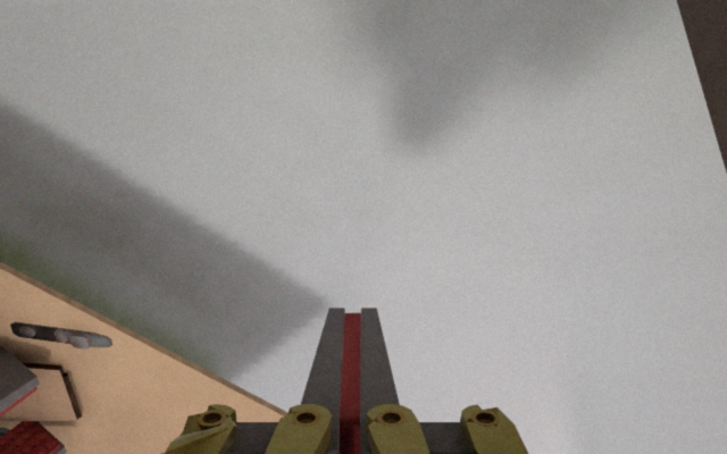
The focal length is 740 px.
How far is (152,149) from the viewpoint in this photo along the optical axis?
298 mm

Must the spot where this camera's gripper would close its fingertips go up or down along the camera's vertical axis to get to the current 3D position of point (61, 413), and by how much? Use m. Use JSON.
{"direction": "down", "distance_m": 0.042}

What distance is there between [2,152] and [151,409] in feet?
0.402

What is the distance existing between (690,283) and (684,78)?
0.344 feet

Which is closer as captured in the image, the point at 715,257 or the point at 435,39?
the point at 435,39

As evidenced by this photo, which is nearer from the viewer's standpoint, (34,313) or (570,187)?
(34,313)

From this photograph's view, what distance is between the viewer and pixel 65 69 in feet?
0.907

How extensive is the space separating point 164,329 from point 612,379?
0.228m

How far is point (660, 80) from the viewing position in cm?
25.8

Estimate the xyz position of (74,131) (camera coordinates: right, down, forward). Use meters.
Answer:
(-0.115, -0.038, 0.295)

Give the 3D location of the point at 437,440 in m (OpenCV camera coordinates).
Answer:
(0.016, 0.045, 0.156)

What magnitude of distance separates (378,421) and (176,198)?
18.8cm

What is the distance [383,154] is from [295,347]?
0.132 meters

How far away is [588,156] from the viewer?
0.926 feet

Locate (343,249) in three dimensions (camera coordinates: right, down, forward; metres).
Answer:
(-0.009, 0.010, 0.327)

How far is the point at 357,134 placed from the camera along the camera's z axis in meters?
0.285

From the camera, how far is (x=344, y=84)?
0.270m

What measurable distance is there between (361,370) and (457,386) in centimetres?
21.5

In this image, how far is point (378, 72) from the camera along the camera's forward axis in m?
0.266

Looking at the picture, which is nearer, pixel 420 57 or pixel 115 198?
pixel 420 57

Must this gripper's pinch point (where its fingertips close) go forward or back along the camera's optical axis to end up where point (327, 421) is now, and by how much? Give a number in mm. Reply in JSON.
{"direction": "back", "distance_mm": 65}

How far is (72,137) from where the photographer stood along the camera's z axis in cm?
29.8

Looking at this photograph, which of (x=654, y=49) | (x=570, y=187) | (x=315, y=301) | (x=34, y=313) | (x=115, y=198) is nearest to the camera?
(x=654, y=49)

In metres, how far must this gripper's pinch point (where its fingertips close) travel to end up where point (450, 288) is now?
0.126

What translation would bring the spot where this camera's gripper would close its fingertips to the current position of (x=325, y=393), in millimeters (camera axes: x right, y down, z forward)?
(-6, 3, -46)

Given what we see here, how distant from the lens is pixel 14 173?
313 mm

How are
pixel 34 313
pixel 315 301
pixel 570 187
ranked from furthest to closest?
pixel 315 301, pixel 570 187, pixel 34 313
